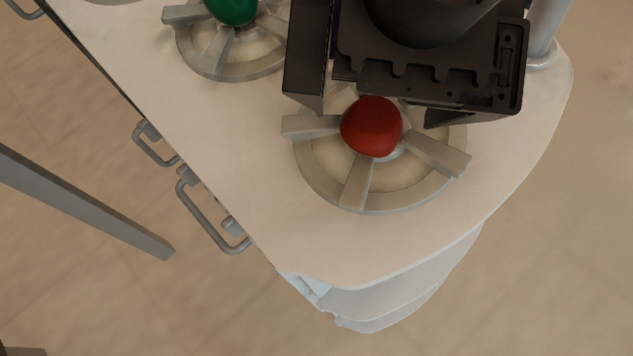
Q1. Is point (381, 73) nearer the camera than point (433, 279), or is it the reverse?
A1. Point (381, 73).

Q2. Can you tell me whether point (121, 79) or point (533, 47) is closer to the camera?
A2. Point (533, 47).

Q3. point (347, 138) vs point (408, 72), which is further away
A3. Point (347, 138).

